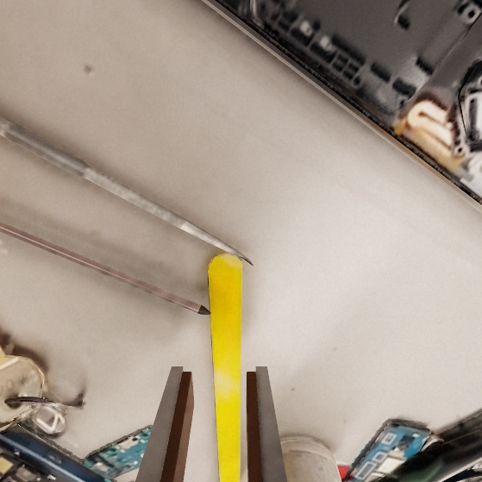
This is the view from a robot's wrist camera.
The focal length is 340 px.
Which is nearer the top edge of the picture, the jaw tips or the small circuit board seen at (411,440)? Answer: the jaw tips
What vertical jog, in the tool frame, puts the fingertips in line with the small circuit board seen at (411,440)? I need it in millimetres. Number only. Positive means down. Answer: +51
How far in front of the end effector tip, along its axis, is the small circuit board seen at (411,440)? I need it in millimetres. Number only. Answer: 19
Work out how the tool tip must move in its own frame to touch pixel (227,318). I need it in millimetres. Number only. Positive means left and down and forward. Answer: [-2, -14, +19]
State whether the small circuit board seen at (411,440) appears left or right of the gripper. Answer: right
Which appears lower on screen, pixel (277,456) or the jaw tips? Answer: pixel (277,456)
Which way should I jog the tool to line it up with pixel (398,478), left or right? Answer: right
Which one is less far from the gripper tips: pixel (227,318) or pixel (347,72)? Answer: pixel (227,318)
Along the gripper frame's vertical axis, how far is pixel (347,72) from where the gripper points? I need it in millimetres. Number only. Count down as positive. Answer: -94
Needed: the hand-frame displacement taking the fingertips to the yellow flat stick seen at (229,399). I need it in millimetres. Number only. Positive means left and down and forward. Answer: [-3, +26, +18]
